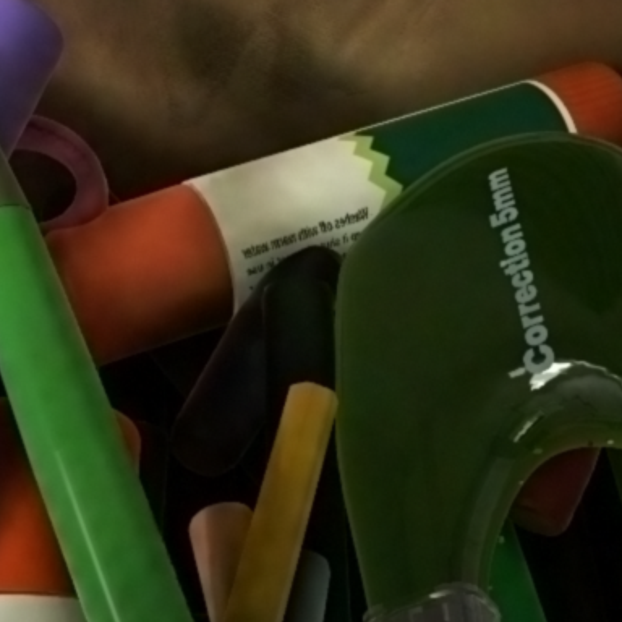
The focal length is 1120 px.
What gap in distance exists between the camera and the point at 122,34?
185mm

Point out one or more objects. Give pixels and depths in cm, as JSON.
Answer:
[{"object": "dark green tape dispenser", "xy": [540, 298], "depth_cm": 13.7}, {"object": "green pencil", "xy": [85, 483], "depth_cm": 11.8}]

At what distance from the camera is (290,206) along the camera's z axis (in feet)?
0.547

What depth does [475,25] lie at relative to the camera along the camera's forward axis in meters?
0.190

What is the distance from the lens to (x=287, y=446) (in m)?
0.136

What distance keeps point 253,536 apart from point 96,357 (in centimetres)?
4.3

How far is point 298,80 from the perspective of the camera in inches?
7.74

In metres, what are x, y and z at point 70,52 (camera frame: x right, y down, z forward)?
(-0.040, -0.043, 0.187)

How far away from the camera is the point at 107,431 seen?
0.122 meters

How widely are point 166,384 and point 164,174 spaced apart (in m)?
0.044

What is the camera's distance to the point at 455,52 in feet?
0.638

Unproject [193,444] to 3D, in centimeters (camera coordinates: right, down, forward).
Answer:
(-1.5, 1.7, 14.6)

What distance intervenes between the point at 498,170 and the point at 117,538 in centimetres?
7.2

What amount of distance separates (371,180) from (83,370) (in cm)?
6.4

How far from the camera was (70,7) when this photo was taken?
18.0cm
